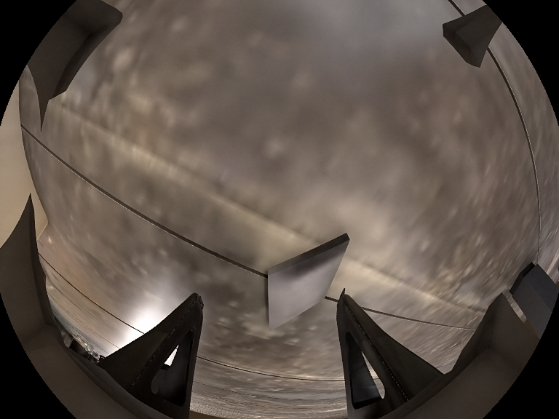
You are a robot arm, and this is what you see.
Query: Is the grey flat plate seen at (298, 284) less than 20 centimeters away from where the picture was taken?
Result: Yes.
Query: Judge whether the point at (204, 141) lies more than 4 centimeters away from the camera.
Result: Yes.
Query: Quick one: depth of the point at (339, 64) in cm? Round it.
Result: Roughly 6 centimeters.
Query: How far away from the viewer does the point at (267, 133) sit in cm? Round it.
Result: Roughly 7 centimeters.
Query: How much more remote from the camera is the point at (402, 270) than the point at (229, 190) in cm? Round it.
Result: Roughly 2 centimeters.
